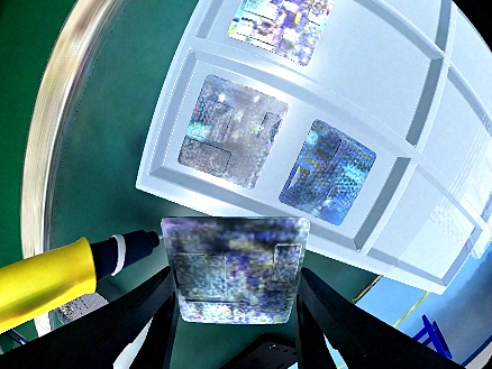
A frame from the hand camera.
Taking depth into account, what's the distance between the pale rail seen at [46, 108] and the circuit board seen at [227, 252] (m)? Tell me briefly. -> 0.199 m or so.
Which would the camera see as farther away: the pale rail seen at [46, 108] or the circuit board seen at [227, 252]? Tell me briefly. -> I'd go with the pale rail.
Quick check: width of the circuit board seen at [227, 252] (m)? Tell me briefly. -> It measures about 0.055 m.
